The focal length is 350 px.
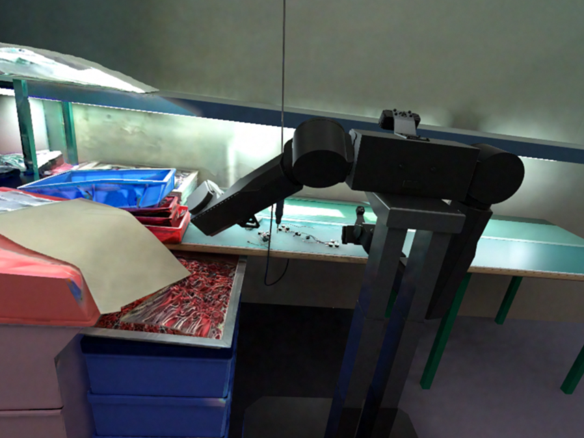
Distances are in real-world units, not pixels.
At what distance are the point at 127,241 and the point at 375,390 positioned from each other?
789 mm

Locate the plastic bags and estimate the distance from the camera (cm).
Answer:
[10, 57], 131.1 cm

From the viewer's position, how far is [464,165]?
0.75 meters

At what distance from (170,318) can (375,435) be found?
0.62 metres

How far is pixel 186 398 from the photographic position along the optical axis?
95.5cm

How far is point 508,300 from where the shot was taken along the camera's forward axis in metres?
2.30

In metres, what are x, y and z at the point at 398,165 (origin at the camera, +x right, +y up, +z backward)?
(0.224, 0.112, -0.737)

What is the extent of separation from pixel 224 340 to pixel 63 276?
1.290ft

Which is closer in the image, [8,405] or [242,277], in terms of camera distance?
[8,405]

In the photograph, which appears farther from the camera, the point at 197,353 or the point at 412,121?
the point at 197,353

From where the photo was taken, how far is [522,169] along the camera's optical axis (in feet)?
2.54

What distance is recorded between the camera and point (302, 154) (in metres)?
0.71

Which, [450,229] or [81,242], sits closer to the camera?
[450,229]

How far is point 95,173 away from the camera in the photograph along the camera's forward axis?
1.38m

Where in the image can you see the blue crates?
(172, 370)

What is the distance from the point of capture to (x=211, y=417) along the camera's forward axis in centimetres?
99.5

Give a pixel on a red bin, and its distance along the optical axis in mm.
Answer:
[147,221], 1217 mm

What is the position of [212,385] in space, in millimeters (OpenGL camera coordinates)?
(-220, -461, -954)

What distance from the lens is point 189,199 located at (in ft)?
3.33

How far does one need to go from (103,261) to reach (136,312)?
0.16 metres

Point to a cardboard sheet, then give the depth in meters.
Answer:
[101,248], 0.878 meters
